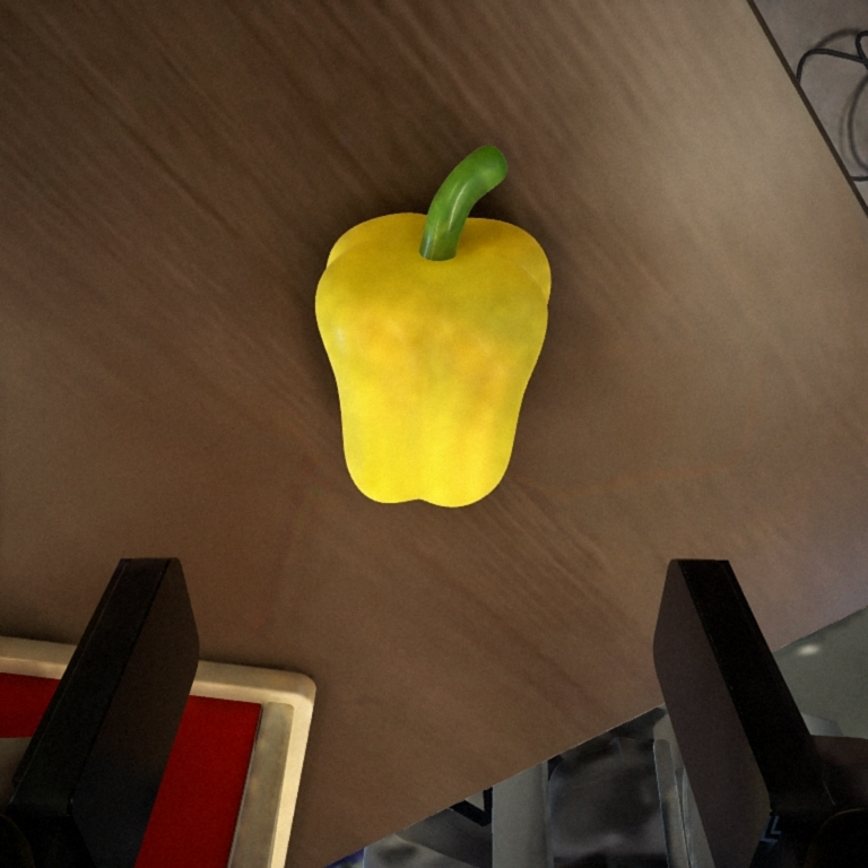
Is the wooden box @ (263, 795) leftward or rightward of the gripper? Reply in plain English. Compared with the jaws, the wooden box @ (263, 795) is off to the left.
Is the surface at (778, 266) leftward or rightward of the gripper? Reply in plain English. Compared with the jaws, the surface at (778, 266) is off to the right.
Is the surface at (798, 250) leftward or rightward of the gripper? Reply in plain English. Compared with the jaws, the surface at (798, 250) is off to the right.
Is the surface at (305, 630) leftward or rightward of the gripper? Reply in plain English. Compared with the jaws, the surface at (305, 630) is off to the left.
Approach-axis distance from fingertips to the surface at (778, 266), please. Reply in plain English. Measured along the approach axis, the fingertips are short of the surface at (778, 266) by 79 mm.
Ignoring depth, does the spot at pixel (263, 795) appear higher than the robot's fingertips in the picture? No.
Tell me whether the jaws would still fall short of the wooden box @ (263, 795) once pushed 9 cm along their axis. No
